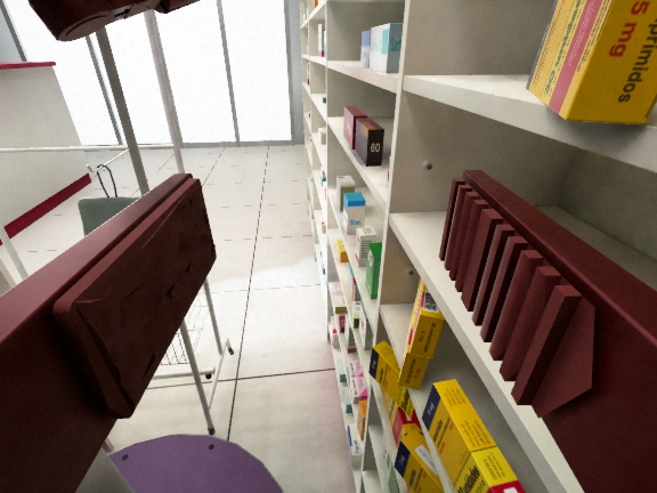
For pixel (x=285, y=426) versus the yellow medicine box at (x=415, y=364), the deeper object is pixel (x=285, y=426).
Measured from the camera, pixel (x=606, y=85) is 10.5 cm away.
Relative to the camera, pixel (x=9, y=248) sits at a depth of 92.7 cm.
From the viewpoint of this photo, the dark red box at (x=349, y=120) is 65.2 cm away.
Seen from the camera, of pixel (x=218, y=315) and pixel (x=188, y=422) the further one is pixel (x=218, y=315).
